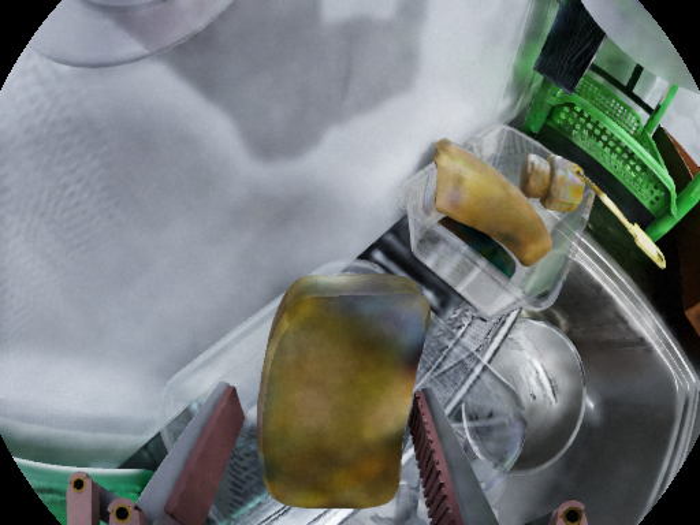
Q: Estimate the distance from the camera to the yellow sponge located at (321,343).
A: around 3.1 in
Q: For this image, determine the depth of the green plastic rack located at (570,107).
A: around 8.9 in
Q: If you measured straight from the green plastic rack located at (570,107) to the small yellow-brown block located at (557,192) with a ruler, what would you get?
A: around 8.4 in
